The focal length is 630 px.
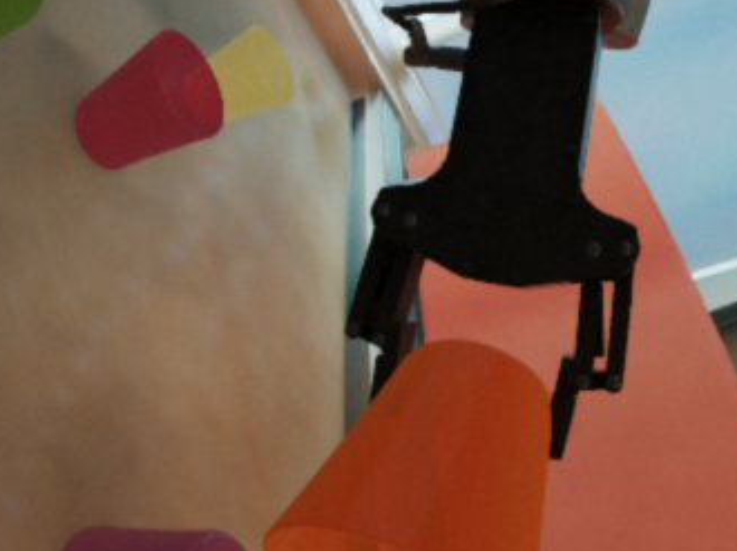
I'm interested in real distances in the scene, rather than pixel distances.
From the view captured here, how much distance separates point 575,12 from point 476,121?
0.164 ft

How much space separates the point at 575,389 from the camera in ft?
0.624

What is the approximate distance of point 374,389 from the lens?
0.690ft

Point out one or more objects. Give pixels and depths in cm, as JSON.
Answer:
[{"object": "yellow cup", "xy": [251, 59], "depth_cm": 48.3}, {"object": "crimson cup", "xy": [155, 79], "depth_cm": 33.9}, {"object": "orange red cup", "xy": [391, 491], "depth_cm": 14.1}]

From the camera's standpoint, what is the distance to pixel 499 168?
0.636 feet

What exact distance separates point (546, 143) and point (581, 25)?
0.140 feet

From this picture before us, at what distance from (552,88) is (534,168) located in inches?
1.07

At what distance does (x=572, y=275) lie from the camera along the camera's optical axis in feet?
0.604

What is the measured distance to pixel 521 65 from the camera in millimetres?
193

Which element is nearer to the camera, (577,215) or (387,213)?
(577,215)

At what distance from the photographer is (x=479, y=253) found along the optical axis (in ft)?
0.641

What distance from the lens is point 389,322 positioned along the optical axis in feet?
0.688

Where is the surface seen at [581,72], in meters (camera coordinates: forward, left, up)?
(0.185, -0.067, 0.065)

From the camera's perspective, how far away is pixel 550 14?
19.0 cm

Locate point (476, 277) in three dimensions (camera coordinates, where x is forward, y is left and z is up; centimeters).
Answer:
(19.5, -3.4, -0.1)

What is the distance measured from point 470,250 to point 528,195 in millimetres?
25

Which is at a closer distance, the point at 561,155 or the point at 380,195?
the point at 561,155

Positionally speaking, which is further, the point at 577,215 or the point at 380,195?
the point at 380,195
